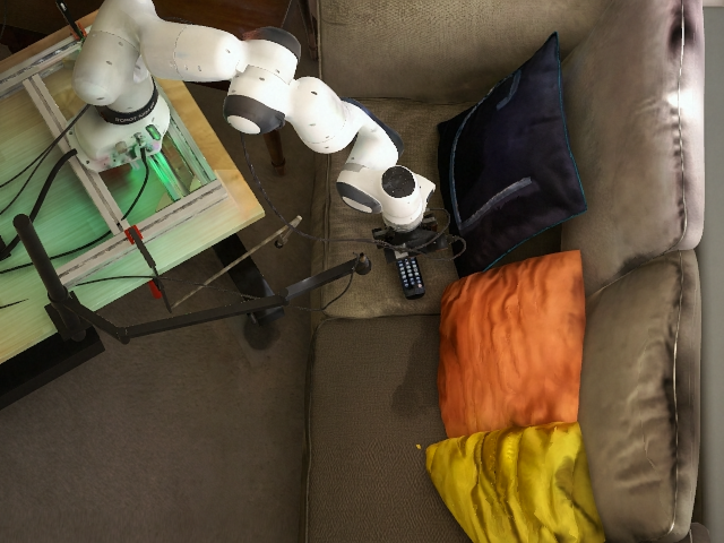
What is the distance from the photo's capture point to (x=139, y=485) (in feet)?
16.516

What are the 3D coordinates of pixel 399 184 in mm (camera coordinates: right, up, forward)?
(77, 177, 4329)

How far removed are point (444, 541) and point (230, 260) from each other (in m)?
0.996

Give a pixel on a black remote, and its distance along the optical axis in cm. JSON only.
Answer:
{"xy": [414, 292], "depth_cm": 467.3}

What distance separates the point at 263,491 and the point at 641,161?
1282 millimetres

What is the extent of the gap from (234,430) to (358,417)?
0.575 m

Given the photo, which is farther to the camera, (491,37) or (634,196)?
(491,37)

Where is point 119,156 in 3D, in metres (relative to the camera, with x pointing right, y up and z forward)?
(-0.515, 0.243, 4.500)

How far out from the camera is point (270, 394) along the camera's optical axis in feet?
16.738

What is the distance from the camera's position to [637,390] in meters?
4.208

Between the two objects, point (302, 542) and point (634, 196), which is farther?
point (302, 542)

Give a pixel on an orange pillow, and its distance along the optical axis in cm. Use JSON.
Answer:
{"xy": [497, 334], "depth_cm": 449.3}

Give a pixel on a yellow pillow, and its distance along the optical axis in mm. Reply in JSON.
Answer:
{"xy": [485, 487], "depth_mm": 4365}

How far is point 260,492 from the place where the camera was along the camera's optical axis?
5.014 metres

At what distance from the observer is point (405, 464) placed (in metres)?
4.527

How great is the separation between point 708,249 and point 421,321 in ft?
2.151

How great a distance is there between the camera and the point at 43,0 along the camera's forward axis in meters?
4.876

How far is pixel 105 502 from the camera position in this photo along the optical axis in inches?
197.75

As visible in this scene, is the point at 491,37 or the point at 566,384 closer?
the point at 566,384

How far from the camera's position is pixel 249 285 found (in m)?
5.062

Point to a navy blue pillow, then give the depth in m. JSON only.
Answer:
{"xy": [533, 169], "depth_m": 4.467}
